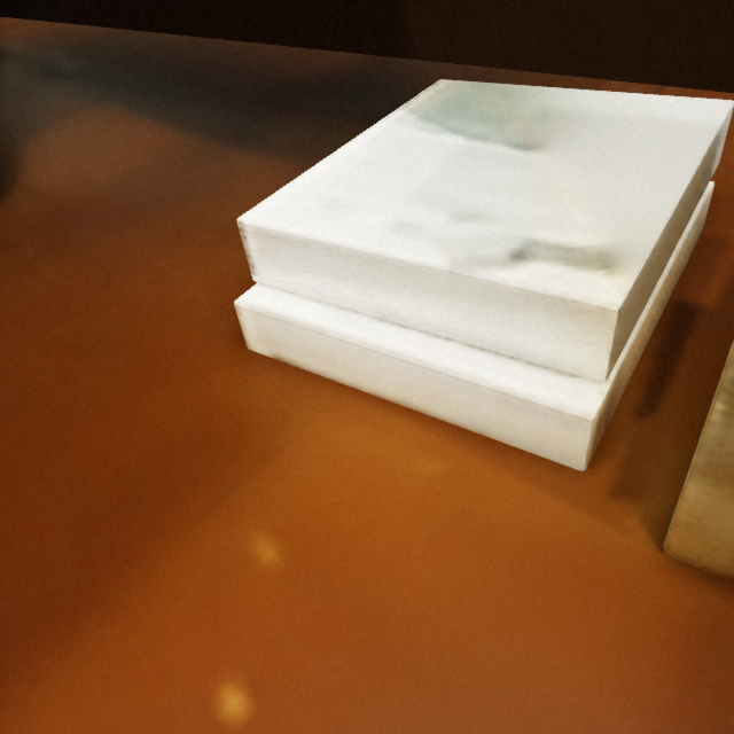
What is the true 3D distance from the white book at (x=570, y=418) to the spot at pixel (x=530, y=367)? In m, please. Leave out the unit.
0.019
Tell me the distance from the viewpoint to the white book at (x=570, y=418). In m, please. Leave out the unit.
0.158
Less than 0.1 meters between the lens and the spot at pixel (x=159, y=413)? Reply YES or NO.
NO.
